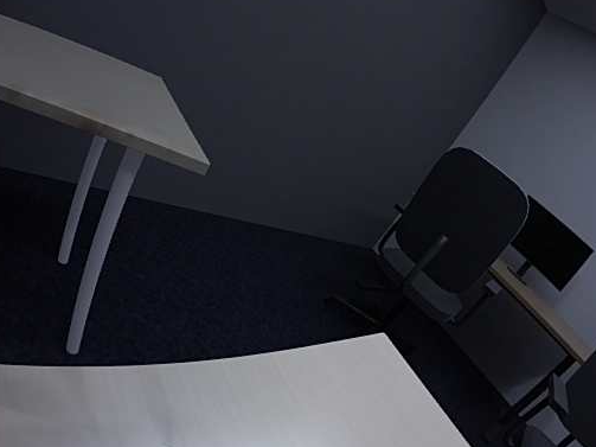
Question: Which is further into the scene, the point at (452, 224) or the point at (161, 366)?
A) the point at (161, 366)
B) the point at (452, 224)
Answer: B

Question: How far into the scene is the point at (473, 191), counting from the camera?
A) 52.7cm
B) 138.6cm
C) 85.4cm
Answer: B

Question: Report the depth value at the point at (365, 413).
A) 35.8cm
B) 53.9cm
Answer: A

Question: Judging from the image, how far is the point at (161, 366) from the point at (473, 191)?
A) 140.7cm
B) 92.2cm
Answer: A

